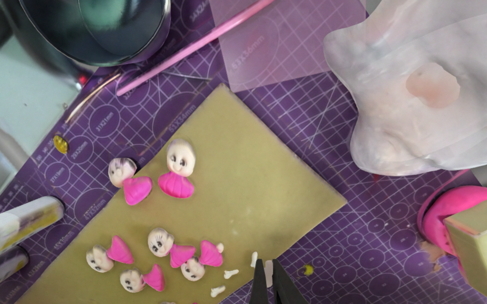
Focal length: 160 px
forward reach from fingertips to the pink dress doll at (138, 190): 0.036 metres
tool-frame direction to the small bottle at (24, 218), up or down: up
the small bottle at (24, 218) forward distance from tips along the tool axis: 0.025 metres
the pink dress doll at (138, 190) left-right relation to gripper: left
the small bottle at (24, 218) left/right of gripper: left
